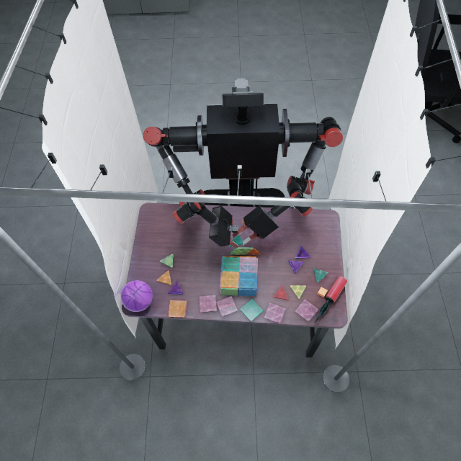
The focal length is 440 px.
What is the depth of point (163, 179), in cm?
321.9
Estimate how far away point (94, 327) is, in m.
1.855
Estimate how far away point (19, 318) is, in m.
2.717
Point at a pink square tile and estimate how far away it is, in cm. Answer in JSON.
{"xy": [271, 310], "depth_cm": 193.3}
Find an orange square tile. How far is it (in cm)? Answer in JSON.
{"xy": [174, 308], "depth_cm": 194.8}
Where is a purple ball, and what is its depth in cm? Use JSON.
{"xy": [137, 292], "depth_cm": 185.3}
